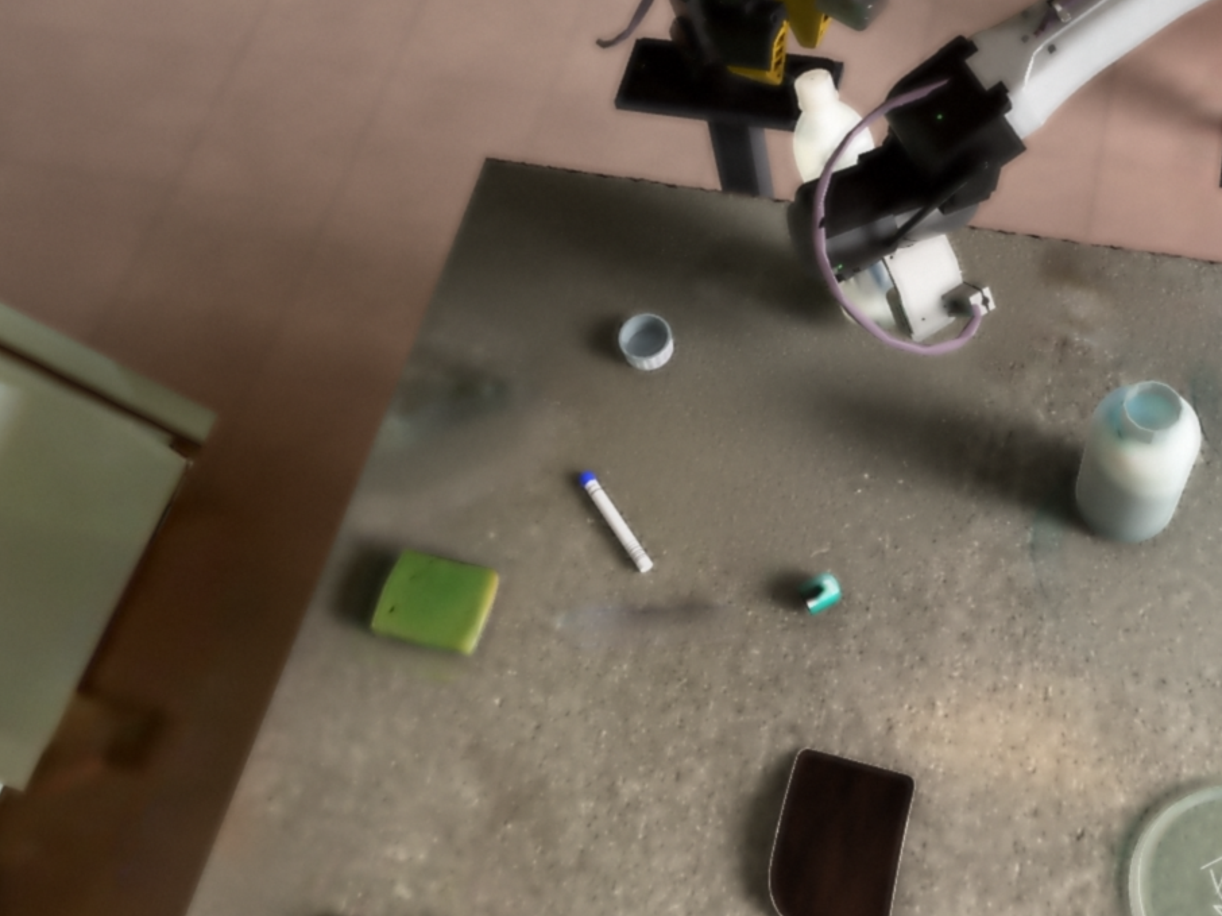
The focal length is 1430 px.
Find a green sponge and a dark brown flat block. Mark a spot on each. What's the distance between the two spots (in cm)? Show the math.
Green sponge: at (452, 598), depth ≈ 113.6 cm
Dark brown flat block: at (845, 905), depth ≈ 98.6 cm
Difference in the image plane ≈ 34.4 cm
Depth difference = 113.6 - 98.6 = 15.0 cm
Total distance = sqrt(difference in the image plane^2 + depth difference^2) = sqrt(34.4^2 + 15.0^2) = 37.5 cm
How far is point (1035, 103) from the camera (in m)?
0.903
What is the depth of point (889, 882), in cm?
98.4
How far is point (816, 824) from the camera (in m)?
1.012
